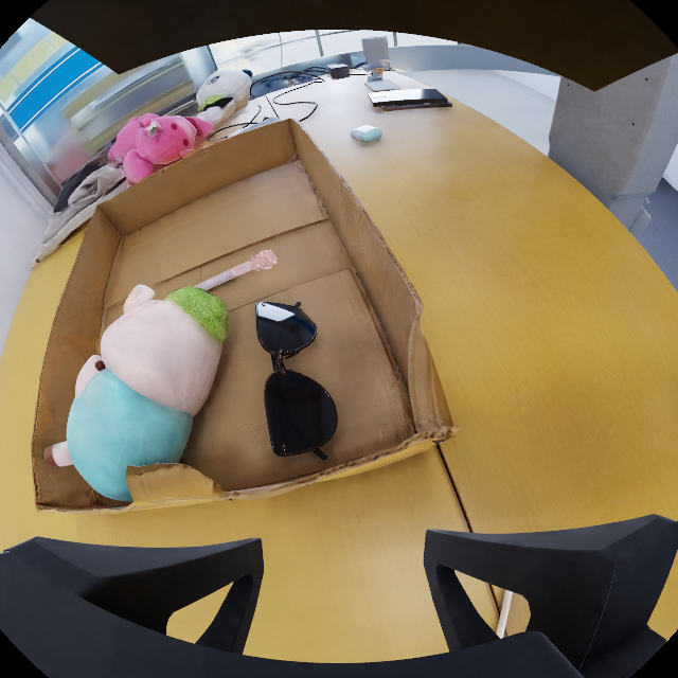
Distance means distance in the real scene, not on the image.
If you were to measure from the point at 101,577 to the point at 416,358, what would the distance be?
165 mm

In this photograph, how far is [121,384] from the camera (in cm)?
18.0

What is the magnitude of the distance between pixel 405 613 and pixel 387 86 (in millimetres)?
939

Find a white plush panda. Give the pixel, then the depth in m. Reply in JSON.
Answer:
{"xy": [226, 93], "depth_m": 0.580}

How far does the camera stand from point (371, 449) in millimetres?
215

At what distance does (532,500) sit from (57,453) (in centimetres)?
38.2

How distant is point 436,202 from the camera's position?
341 mm

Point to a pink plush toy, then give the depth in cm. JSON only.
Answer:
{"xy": [170, 134], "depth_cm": 48.5}

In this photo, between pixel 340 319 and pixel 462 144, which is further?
pixel 462 144

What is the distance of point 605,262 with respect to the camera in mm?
264

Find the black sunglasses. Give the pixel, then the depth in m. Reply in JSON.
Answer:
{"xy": [305, 399], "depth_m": 0.222}

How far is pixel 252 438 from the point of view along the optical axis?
233 millimetres

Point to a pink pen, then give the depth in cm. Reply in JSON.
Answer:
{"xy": [268, 260], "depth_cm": 30.7}

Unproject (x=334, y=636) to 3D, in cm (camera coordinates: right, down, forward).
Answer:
(-0.4, 22.2, 15.3)

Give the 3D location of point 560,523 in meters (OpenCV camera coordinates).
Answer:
(0.172, 0.143, 0.164)

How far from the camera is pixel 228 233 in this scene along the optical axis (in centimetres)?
36.3

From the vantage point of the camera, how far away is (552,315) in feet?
0.810

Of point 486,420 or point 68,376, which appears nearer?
point 486,420

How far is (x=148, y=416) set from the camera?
0.179 metres

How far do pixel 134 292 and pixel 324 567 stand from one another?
270 millimetres

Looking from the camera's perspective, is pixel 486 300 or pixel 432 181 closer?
pixel 486 300
